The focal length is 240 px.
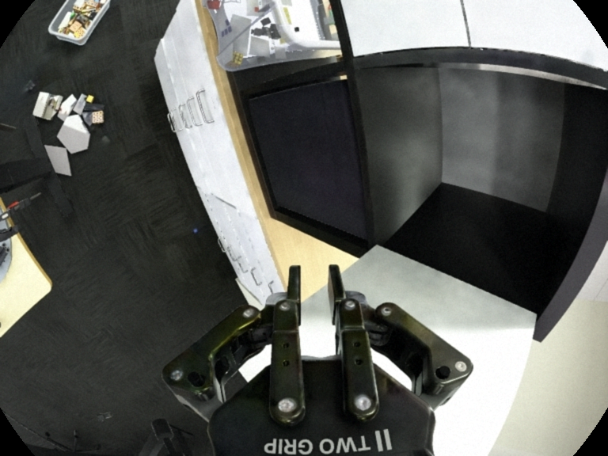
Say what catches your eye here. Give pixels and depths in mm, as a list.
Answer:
- drawer (244, 233): 982 mm

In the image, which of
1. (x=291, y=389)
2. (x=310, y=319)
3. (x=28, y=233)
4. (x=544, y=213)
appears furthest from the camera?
(x=28, y=233)

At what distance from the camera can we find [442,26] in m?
0.172

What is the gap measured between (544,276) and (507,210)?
9.44 inches

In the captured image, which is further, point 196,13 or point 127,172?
point 127,172

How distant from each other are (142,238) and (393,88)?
1477mm

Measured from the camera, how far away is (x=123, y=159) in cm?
105.1

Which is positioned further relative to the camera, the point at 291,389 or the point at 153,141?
the point at 153,141

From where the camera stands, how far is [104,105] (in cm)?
87.2

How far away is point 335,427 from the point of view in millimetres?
61

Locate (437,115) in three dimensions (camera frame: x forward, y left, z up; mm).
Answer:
(517, -345, 292)

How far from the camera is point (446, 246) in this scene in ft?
1.421

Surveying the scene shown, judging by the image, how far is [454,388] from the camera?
7.2 centimetres

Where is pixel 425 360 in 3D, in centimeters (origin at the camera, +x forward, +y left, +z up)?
(8.6, -5.3, -5.8)

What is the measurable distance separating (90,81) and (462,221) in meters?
1.700

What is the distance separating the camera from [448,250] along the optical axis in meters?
0.423

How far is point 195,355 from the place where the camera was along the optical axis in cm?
8.6

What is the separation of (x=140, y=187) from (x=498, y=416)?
159.7cm
